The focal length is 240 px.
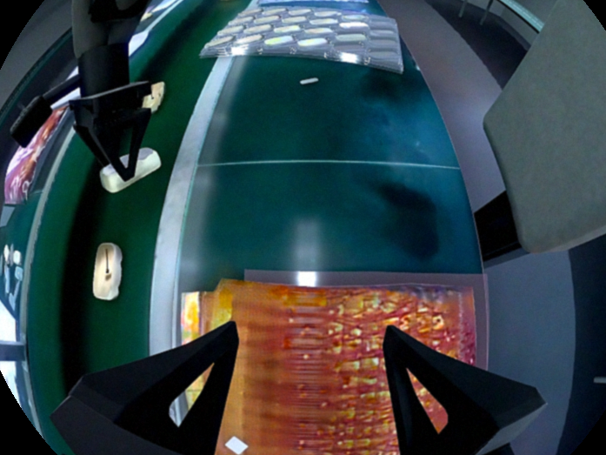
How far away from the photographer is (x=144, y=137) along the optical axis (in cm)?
34.7

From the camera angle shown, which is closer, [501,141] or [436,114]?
[501,141]

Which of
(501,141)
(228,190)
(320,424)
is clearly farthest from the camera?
(228,190)

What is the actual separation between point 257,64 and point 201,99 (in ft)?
0.435

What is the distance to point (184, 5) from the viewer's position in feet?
2.038

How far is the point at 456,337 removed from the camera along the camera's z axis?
8.34 inches

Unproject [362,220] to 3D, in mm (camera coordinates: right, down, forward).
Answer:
(71, -8, 278)

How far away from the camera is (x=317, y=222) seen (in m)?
0.280

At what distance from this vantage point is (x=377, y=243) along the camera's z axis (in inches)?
10.57

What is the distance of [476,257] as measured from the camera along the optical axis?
255mm

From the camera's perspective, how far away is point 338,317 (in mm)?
229

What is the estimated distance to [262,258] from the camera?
26.8 centimetres

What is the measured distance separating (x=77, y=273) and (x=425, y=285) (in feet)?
1.683

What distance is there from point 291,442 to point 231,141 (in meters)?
0.391

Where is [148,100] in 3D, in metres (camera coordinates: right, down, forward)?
(-0.314, -0.250, 0.364)

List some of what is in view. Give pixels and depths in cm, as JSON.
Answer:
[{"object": "grey metal rail", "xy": [180, 191], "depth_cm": 30.0}, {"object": "clear plastic tray", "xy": [364, 50], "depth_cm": 36.9}]

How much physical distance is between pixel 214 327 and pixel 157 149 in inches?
11.70

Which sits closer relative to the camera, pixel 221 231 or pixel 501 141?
pixel 501 141
